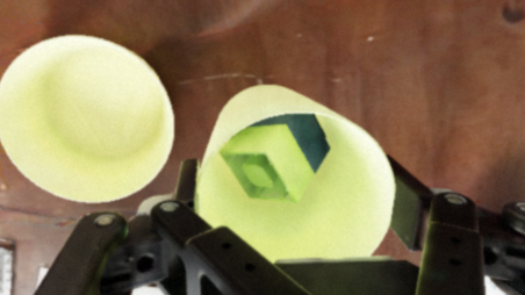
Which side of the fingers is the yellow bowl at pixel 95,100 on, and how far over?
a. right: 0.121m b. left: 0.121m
b.
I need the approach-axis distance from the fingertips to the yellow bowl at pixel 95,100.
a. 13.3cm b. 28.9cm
a.
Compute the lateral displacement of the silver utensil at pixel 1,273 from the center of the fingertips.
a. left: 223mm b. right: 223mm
a.
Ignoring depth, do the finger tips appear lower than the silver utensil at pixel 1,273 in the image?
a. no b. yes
a.
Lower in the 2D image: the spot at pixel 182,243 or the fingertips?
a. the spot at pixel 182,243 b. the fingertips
a.
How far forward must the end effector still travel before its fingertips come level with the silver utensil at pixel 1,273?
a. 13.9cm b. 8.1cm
a.
